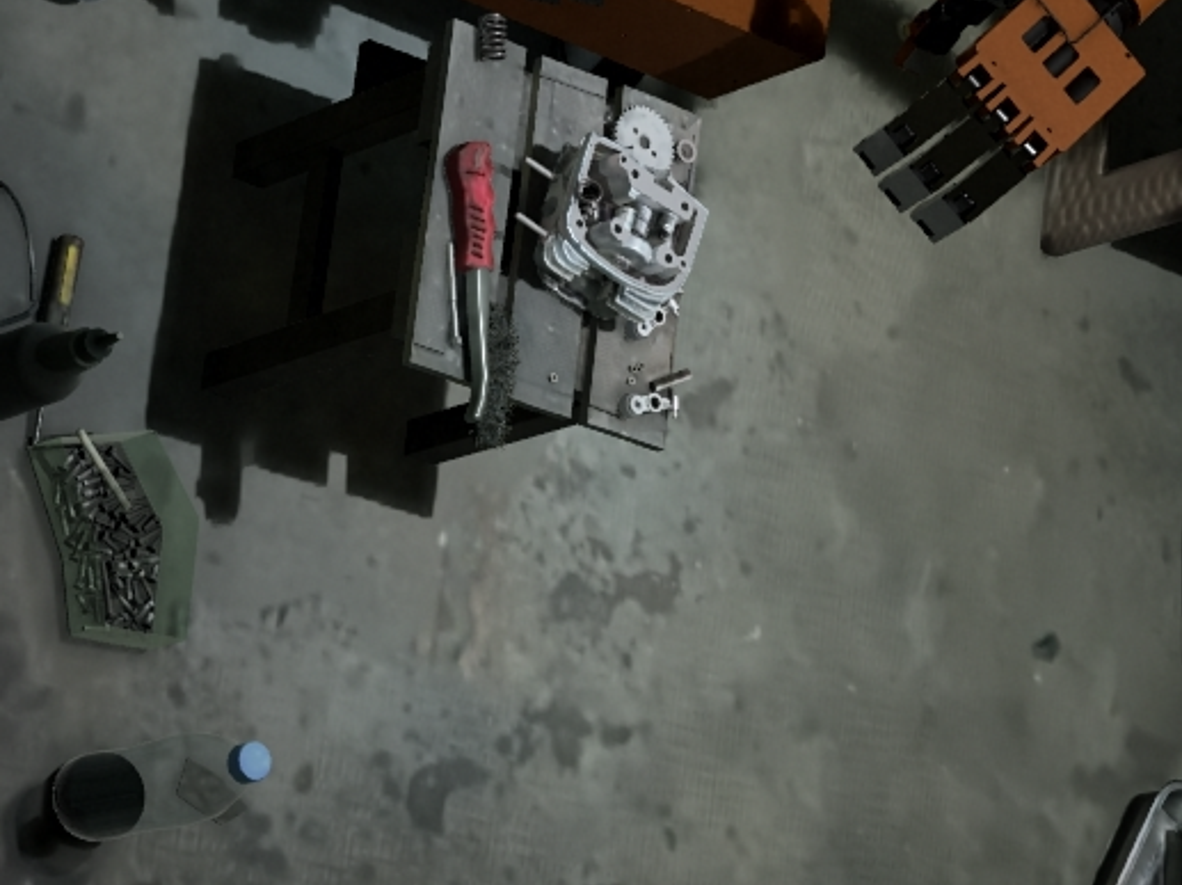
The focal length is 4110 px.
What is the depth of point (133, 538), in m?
3.52
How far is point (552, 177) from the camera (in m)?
3.44
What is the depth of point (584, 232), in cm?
340.4
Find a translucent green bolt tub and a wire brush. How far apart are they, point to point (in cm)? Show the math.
Translucent green bolt tub: pixel (184, 556), depth: about 350.7 cm
Wire brush: pixel (492, 371), depth: about 338.3 cm
Difference in the image plane: about 31.8 cm
Depth difference = 350.7 - 338.3 = 12.4 cm
Total distance = sqrt(difference in the image plane^2 + depth difference^2) = sqrt(31.8^2 + 12.4^2) = 34.1 cm
